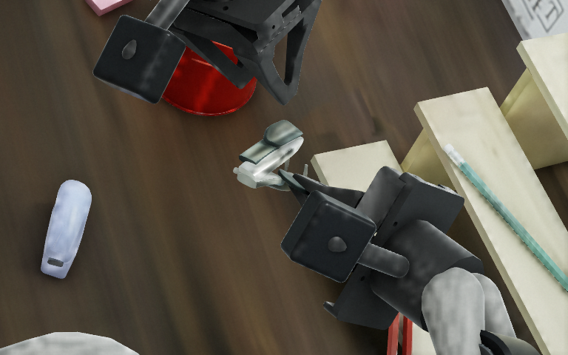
[request] For this photo, is the teal green pencil near (552,268) or the spot at pixel (408,303) closer to the camera?
[reply] The spot at pixel (408,303)
[request] For this photo, is the lilac mini stapler near (65,216) or the spot at pixel (428,54) closer to the camera?
[reply] The lilac mini stapler near (65,216)
[request] Can you tell how far the spot at pixel (333,290) is from the camera (metres)?
[reply] 1.38 meters
[request] What's the depth of the spot at pixel (27,140) in this frame (metres)?
[reply] 1.38 meters
[request] Camera distance of the spot at pixel (77,32) (metres)?
[reply] 1.46 meters
[request] At what distance from the camera does the spot at pixel (219,234) appear (metres)?
[reply] 1.38 meters
[request] How far into the scene is the spot at pixel (314,131), counting from the camera (metres)?
[reply] 1.47 meters
[request] The teal green pencil near (552,268) to the lilac mini stapler near (65,216), how far (metres)?
[reply] 0.37 meters
